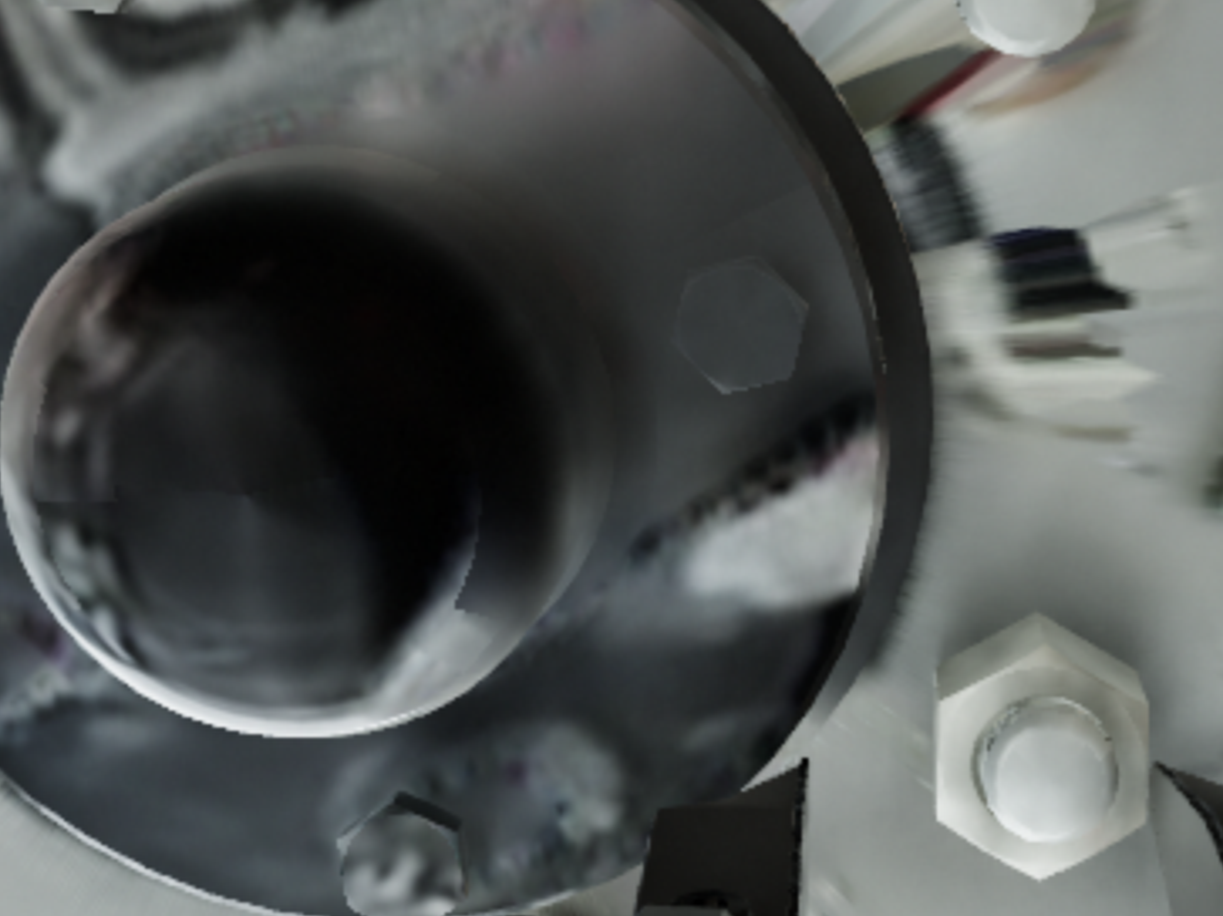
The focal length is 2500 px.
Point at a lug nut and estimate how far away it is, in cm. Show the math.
Pixel: (1032, 648)
Opposite edges: (1041, 617), (1041, 878)
Size in the image = 878 - 617 = 261 px
True size ≈ 2.4 cm
Distance from the camera = focal length × true size / size in the image = 2500 × 2.4 / 261 = 23.0 cm
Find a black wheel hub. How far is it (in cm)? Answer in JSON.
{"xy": [237, 244], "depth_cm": 18.9}
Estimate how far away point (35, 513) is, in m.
0.191
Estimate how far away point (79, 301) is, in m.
0.191
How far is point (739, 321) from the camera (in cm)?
21.6
